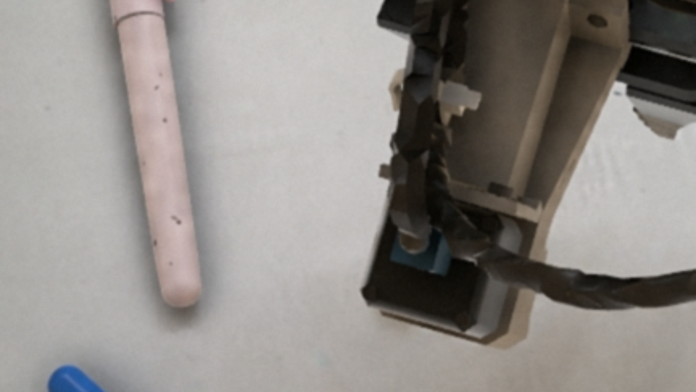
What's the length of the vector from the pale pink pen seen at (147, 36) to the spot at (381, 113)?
Around 0.2 feet
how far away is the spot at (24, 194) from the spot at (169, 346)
Around 0.2 feet
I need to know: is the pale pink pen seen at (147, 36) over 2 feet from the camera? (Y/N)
Y
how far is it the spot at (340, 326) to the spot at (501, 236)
Around 0.5 feet
